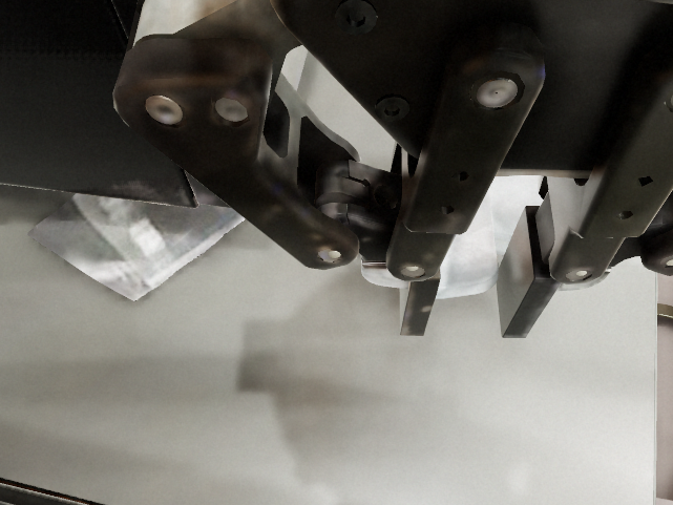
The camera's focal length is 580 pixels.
Query: Quick one: pixel 91,3 nearer the lens than pixel 215,146?
Result: no
Query: Find the depth of pixel 495,128.
Result: about 80 millimeters
Query: Could you estimate how far pixel 334,472 is from the camera?
Result: about 183 millimeters
Query: Say the depth of pixel 397,409.
Result: about 193 millimeters
Query: Give me the range from the camera to pixel 593,307.
Result: about 210 millimeters
